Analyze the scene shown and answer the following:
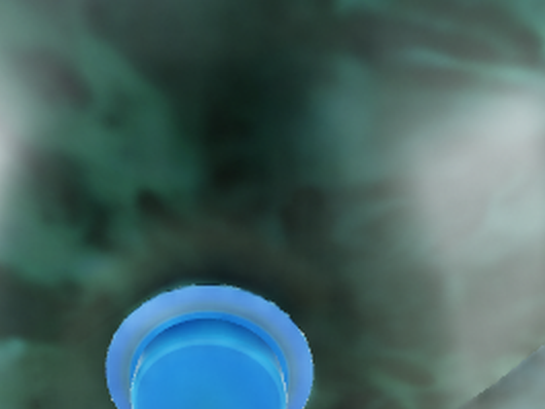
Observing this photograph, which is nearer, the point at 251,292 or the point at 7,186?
the point at 7,186

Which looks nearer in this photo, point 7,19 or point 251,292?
point 7,19

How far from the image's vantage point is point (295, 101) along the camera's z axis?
0.09 metres

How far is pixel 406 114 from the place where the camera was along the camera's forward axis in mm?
90

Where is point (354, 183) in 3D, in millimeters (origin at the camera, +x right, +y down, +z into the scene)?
(16, -4, 96)

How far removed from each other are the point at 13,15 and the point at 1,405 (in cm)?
9.3

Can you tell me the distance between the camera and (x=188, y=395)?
0.10m

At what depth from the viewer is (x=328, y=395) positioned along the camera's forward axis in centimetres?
12.1

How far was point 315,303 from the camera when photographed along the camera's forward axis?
4.37 inches

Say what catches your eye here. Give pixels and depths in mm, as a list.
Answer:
- blue valve cap [219, 368]: 101 mm

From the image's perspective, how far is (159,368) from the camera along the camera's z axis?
0.328ft

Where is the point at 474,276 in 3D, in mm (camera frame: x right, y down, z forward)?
(42, 16, 109)

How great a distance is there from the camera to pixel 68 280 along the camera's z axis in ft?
0.32

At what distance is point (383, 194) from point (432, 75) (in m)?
0.02

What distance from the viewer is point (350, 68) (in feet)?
0.28

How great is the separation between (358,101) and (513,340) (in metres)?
0.07

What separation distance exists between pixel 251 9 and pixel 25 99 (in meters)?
0.04
